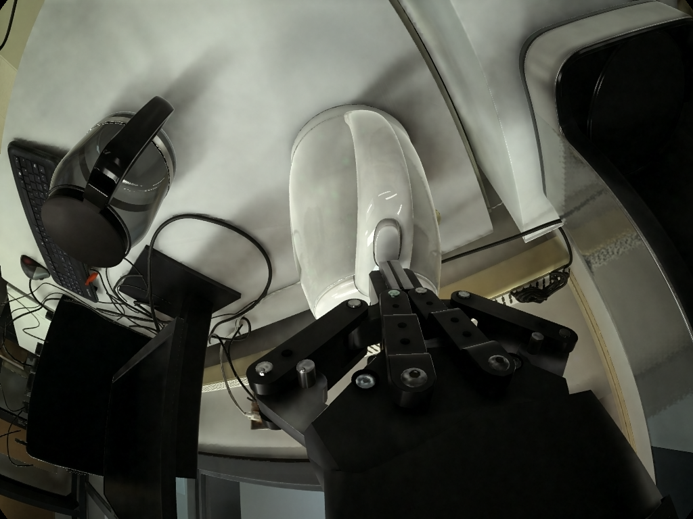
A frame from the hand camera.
Prompt: Checking: how far is the computer mouse at (x=34, y=269) from my camera right now?
Response: Maybe 17.8 inches.

Prompt: distance from camera to the black cable at (x=164, y=224)?
Response: Somewhere near 16.7 inches.

Prompt: Estimate how far the black cable at (x=164, y=224) lies from the surface at (x=305, y=453) in the physical scene.
Response: roughly 21.0 inches

Prompt: How far is the surface at (x=356, y=115) located from the surface at (x=246, y=255)?
Response: About 15.0 inches.

Prompt: What's the front-to-back distance from the black monitor at (x=169, y=414) to the surface at (x=305, y=453), relative to the camera?
Response: Depth difference is 11.1 inches.

Prompt: i need the depth for the surface at (x=361, y=73)
Response: The surface at (x=361, y=73) sits about 11.2 inches away.

